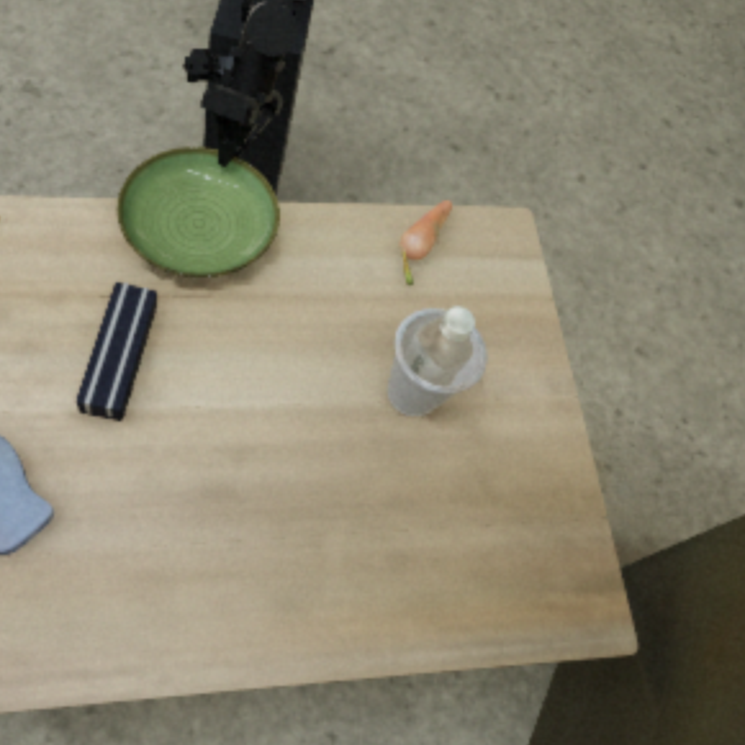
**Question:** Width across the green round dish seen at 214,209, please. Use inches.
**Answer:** 7.9 inches

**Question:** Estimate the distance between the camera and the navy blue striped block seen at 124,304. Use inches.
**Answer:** 37.4 inches

